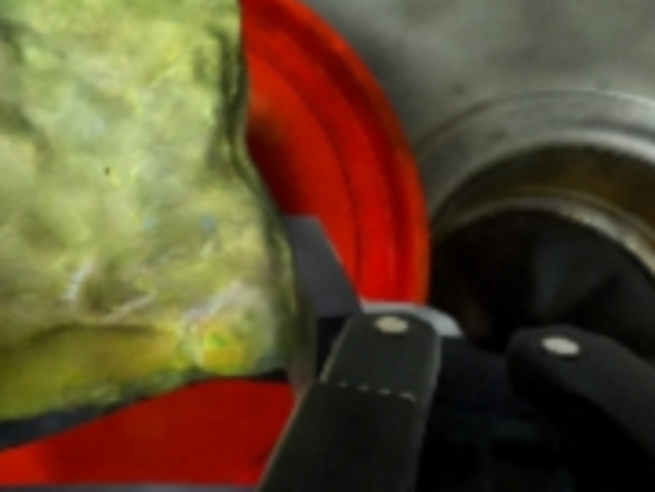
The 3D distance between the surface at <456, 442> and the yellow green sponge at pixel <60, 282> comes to 2.5 in.
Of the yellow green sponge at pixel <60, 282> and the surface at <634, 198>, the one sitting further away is the surface at <634, 198>.
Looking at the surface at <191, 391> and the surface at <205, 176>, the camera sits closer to the surface at <205, 176>.
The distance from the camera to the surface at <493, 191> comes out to 11.8 in.
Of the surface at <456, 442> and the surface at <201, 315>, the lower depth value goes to the surface at <456, 442>.
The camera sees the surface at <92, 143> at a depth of 6.8 in.
